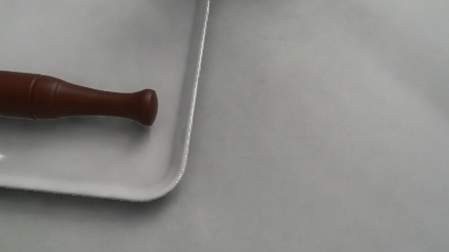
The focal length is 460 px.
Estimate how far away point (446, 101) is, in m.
0.323
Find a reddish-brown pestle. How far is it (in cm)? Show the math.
Position in the image: (48, 92)
Endpoints: (45, 119), (50, 75)
Size in the image = sqrt((50 - 45)^2 + (119 - 75)^2) = 44 px
Real size ≈ 2.9 cm
Distance = focal length * real size / size in the image = 460 * 2.9 / 44 = 30.3 cm
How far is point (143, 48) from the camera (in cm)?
35.2
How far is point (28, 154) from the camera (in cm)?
30.1
